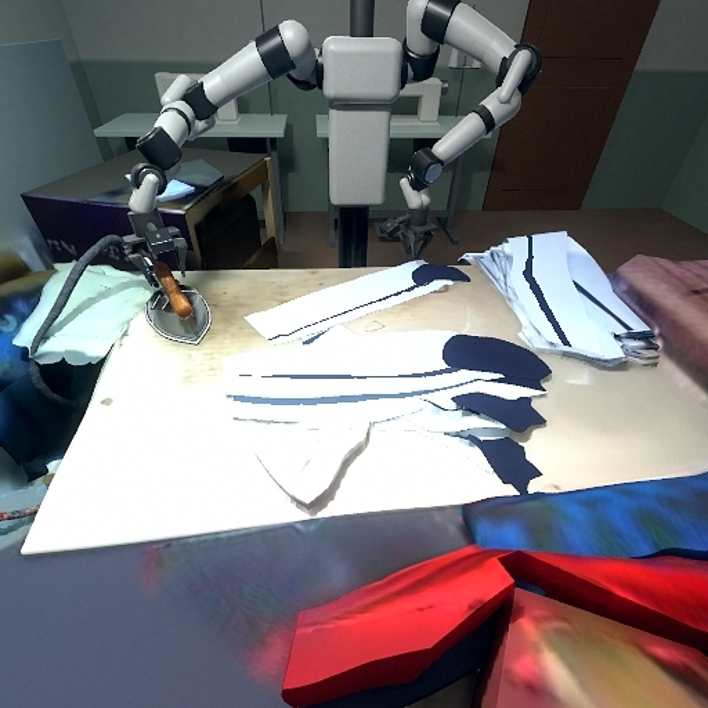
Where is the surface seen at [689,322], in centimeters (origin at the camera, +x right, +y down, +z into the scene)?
(64.3, -6.0, 76.8)

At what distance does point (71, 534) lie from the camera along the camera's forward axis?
1.758ft

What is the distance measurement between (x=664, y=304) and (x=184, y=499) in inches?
37.69

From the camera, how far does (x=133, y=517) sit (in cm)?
55.5

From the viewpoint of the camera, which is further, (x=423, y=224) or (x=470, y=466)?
(x=423, y=224)

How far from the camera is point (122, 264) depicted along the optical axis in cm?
127.3

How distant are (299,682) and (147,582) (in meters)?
0.264

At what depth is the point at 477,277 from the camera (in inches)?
42.91

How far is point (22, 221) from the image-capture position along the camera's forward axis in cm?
118.9

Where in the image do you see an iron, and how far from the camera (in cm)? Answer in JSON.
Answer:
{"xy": [180, 310], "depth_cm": 79.9}

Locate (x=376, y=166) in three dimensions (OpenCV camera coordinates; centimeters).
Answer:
(6.6, -54.3, 116.1)

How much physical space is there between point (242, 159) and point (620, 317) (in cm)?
135.5

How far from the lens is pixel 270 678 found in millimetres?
434

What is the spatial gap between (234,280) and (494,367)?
0.682 metres

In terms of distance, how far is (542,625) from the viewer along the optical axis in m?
0.369

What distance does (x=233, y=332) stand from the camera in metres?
0.879

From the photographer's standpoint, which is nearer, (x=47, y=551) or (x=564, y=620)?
(x=564, y=620)

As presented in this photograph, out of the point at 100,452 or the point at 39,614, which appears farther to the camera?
the point at 100,452
